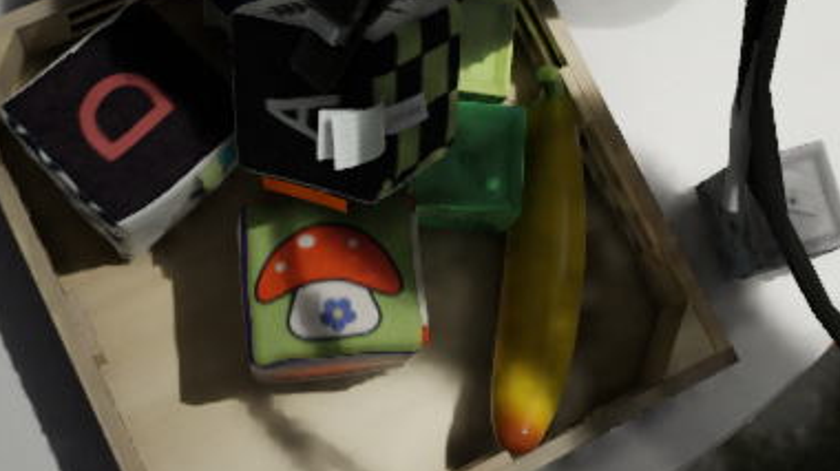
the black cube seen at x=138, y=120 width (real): 8.6 cm.
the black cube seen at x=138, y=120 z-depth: 69.4 cm.
